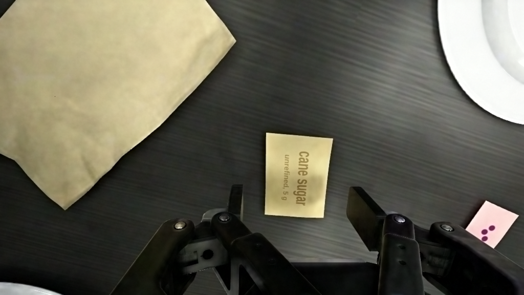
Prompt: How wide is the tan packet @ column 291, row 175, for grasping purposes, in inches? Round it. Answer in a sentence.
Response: The width of the tan packet @ column 291, row 175 is 2 inches.

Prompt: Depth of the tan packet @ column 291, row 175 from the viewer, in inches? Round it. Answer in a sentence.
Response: In camera coordinates, the tan packet @ column 291, row 175 has a depth of 7 inches.

